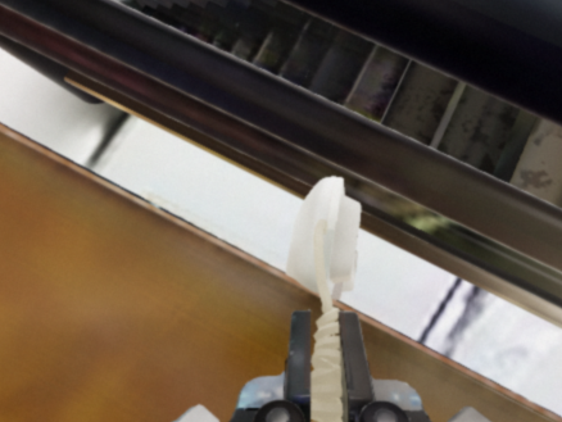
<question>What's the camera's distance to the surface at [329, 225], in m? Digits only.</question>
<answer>0.149</answer>
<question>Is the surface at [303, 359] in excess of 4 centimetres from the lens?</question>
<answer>Yes</answer>
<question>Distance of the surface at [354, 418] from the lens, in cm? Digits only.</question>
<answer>8.8</answer>
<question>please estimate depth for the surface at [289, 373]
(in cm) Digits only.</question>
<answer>9.6</answer>
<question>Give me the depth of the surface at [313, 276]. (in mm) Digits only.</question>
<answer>145</answer>
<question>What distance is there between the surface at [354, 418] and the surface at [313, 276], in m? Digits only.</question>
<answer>0.062</answer>
